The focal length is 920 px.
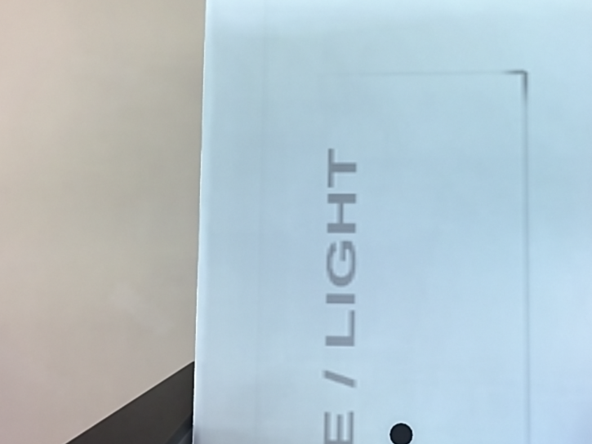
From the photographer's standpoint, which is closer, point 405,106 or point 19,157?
point 405,106

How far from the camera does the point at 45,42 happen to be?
0.947 feet

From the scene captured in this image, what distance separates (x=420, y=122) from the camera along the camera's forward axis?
8.7 centimetres

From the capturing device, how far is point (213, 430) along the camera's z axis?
8.7 centimetres

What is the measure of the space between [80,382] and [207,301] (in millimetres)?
208

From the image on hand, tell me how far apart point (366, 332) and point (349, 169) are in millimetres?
15

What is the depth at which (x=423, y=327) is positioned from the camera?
0.085 meters

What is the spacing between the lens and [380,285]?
0.283 ft

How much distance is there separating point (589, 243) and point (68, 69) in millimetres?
231

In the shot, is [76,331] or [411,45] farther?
[76,331]

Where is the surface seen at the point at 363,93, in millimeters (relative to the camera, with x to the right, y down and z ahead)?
(6, -12, 88)

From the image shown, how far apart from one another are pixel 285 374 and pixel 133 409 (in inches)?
0.64

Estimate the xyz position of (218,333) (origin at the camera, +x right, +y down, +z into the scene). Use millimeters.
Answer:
(-7, 11, 88)

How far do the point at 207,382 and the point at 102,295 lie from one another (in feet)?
0.665

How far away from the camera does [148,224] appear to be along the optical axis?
0.929 ft

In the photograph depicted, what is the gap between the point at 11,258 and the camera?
0.943 ft

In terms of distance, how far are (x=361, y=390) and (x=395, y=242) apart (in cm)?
1.4

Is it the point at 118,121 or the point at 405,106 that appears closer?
the point at 405,106

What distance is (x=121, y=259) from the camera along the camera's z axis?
0.931 feet

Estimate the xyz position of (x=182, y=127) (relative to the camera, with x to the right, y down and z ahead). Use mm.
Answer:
(-35, -29, 283)

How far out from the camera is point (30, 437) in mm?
285
